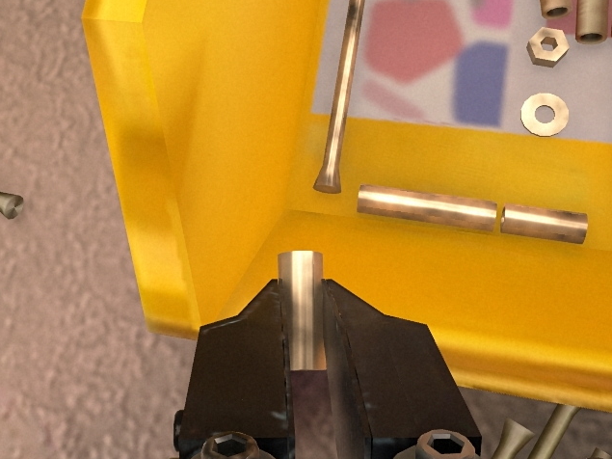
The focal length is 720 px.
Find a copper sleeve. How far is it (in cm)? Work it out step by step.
Position in the image: (393, 206)
Opposite edges: (357, 198), (496, 216)
Apparent span = √((496 − 357)² + (216 − 198)²) = 140 px
Real span ≈ 3.7 cm
Distance from the camera = focal length × real span / apparent span = 720 × 3.7 / 140 = 19.0 cm
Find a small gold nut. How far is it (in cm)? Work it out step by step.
Position in the image: (540, 58)
Opposite edges: (532, 63), (562, 32)
Apparent span = √((562 − 532)² + (63 − 32)²) = 43 px
Real span ≈ 1.2 cm
Distance from the camera = focal length × real span / apparent span = 720 × 1.2 / 43 = 20.1 cm
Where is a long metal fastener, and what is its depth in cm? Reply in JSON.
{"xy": [348, 62], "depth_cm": 21.2}
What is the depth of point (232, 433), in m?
0.066
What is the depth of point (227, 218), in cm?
16.0
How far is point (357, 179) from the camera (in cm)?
20.9
